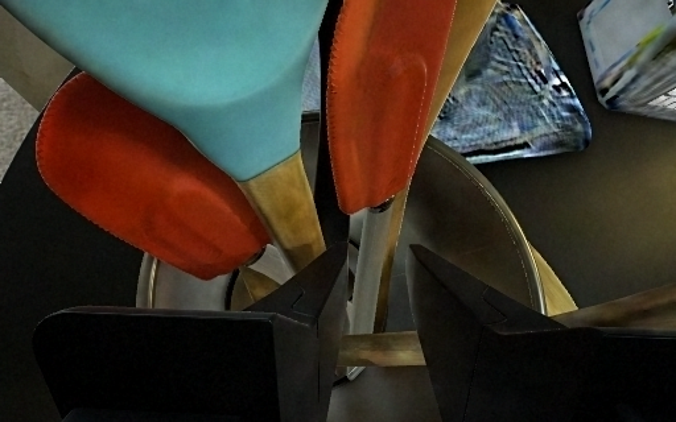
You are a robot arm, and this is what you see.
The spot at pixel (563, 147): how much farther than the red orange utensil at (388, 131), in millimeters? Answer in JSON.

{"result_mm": 265}

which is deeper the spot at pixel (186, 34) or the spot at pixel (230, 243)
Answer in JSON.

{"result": "spot at pixel (230, 243)"}

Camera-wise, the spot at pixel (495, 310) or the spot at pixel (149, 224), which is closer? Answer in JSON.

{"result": "spot at pixel (495, 310)"}

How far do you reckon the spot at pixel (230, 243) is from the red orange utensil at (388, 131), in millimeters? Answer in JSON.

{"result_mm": 62}

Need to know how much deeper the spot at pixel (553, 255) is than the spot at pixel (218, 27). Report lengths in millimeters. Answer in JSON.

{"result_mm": 258}

